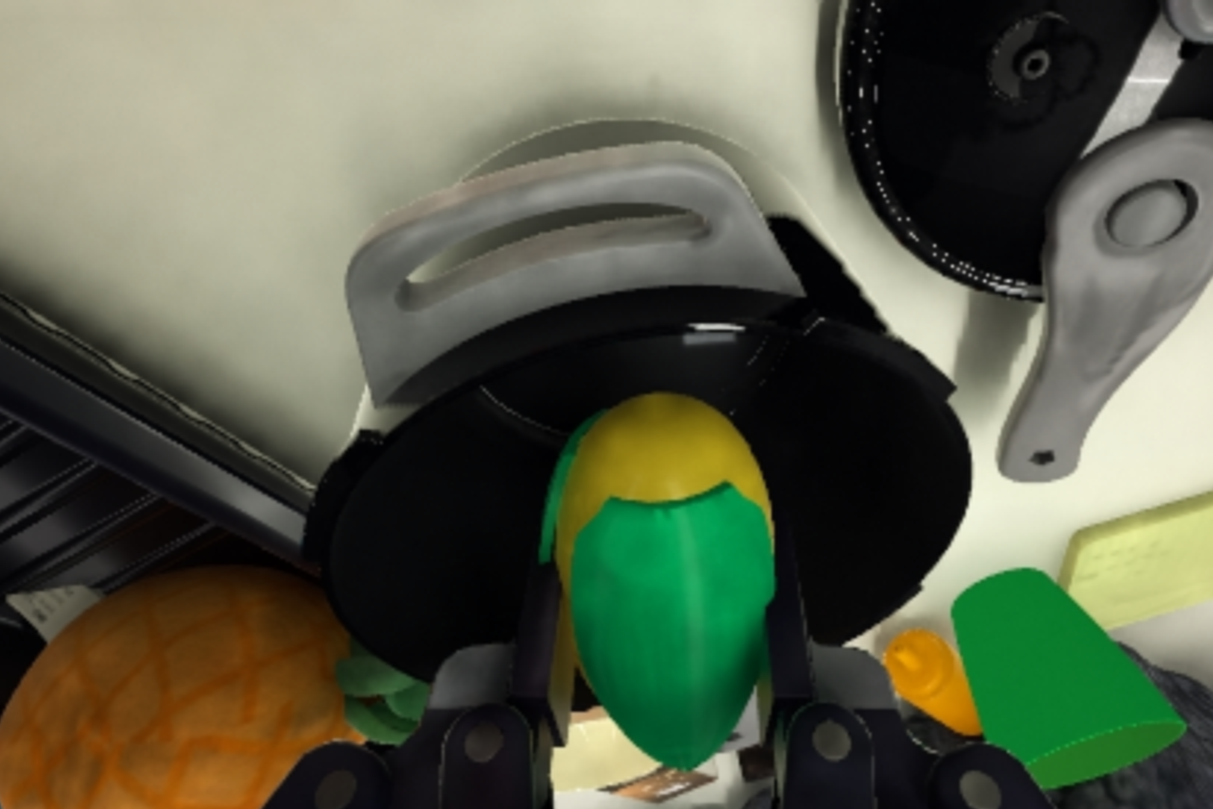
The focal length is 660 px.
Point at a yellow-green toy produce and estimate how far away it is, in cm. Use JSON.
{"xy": [696, 519], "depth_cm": 9.5}
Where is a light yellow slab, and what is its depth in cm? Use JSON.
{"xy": [1123, 551], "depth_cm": 31.0}
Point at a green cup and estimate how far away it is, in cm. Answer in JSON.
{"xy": [1105, 710], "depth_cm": 26.1}
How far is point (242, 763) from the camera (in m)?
0.170
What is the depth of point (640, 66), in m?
0.137
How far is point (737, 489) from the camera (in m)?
0.099
